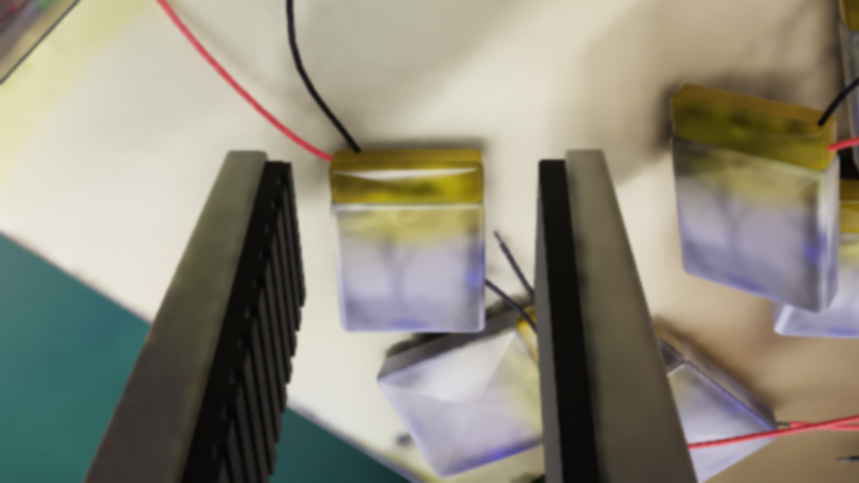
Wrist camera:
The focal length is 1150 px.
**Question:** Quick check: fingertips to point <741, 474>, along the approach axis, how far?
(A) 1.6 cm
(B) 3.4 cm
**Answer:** (A) 1.6 cm

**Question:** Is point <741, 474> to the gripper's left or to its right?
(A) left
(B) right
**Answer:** (B) right

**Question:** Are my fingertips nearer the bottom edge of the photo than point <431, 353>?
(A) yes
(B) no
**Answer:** (B) no

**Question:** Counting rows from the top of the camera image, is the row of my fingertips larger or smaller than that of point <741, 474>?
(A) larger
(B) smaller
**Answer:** (B) smaller

